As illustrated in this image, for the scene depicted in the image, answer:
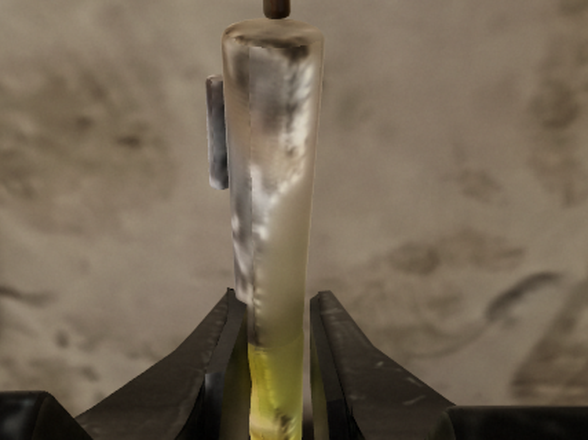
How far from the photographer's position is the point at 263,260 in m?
0.13

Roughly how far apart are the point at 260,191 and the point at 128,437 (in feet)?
0.18

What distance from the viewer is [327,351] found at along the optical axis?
105 millimetres

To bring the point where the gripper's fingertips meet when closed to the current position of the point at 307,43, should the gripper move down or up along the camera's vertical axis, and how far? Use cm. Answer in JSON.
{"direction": "up", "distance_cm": 4.1}

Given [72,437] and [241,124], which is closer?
[72,437]

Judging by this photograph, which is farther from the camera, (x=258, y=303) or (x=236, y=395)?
(x=258, y=303)

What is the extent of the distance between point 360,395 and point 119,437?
0.098 ft

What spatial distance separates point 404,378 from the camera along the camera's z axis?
0.305 feet

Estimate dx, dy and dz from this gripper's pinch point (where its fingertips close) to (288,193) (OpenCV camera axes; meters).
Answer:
(0.003, -0.018, -0.023)

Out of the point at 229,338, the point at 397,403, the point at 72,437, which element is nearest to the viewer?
the point at 72,437

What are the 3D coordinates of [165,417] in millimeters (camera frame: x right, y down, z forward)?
(-15, 23, 82)

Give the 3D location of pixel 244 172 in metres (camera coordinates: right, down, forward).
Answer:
(-0.008, -0.008, 0.119)

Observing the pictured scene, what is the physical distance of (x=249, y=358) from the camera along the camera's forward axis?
0.462 ft

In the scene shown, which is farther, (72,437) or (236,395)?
(236,395)

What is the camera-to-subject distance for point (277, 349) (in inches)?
5.46

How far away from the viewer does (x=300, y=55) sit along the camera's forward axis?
109 mm

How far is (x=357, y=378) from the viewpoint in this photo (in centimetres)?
9.3

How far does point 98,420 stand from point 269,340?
0.190ft

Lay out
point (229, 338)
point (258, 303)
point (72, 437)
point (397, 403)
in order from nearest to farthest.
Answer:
point (72, 437)
point (397, 403)
point (229, 338)
point (258, 303)

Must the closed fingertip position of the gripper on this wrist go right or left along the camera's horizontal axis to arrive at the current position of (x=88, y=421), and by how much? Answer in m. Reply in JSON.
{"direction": "left", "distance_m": 0.020}

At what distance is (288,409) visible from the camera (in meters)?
0.15

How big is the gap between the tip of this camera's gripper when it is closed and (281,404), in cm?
2.5

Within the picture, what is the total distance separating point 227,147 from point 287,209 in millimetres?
15

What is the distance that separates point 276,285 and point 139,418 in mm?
51

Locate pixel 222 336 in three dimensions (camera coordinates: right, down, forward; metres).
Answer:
(-0.011, 0.019, 0.114)

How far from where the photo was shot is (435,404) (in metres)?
0.08
